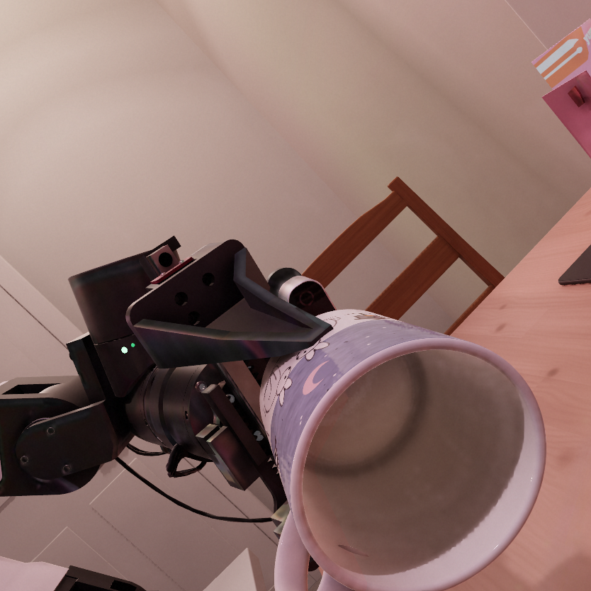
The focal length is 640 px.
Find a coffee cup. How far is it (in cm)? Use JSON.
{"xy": [441, 467], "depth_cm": 24.1}
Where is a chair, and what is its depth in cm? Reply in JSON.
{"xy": [438, 249], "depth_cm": 131.1}
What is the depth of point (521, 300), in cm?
74.9
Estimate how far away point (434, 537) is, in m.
0.216
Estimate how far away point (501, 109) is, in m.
1.197
